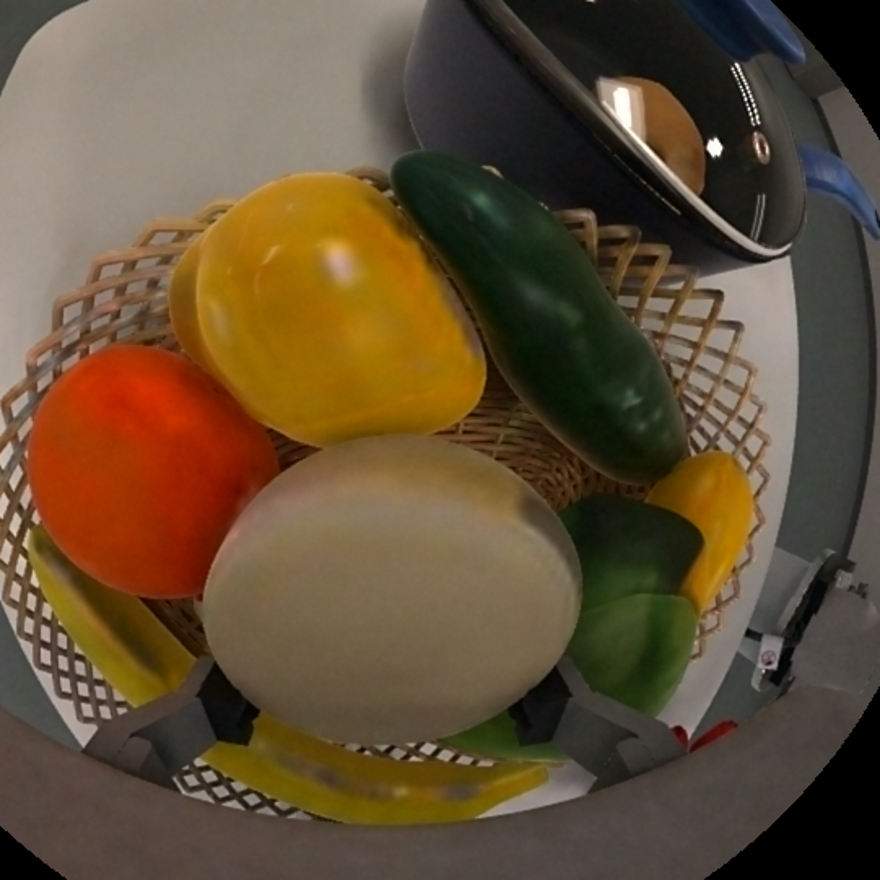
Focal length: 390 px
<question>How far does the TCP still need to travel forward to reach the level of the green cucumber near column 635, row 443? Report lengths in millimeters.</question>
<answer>25 mm</answer>
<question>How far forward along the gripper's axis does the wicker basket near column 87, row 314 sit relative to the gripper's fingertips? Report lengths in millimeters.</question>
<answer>10 mm</answer>
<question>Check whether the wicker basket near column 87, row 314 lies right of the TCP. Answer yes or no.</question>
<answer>no</answer>
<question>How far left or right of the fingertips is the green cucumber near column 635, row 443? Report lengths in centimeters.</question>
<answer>right 7.7 cm</answer>
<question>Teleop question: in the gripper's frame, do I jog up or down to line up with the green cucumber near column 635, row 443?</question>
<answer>up</answer>
